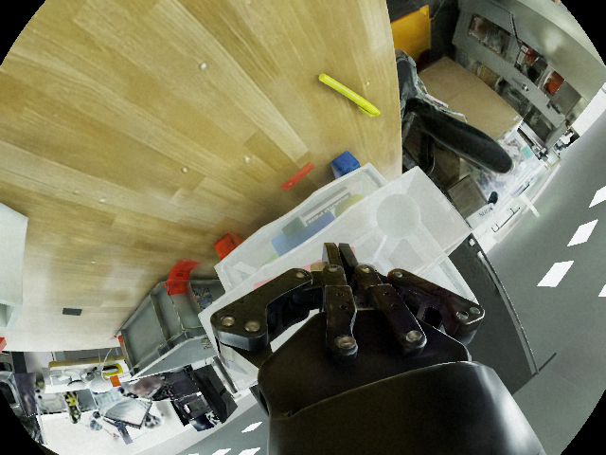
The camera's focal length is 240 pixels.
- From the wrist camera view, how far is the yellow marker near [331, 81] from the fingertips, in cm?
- About 18.4 centimeters.
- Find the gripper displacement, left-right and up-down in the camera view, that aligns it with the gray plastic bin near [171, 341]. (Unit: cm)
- Approximately 24.5 centimeters to the left and 21.9 centimeters down.
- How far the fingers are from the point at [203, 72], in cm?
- My estimate: 18.1 centimeters.
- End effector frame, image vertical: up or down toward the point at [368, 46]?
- Up, in the image.
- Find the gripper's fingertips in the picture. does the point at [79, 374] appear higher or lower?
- In the picture, the point at [79, 374] appears lower than the gripper's fingertips.
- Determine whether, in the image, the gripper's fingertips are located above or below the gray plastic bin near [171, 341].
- In the image, the gripper's fingertips are above the gray plastic bin near [171, 341].
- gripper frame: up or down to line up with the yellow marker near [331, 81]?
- To aim directly at the yellow marker near [331, 81], the end effector must shift, in its own frame, up.
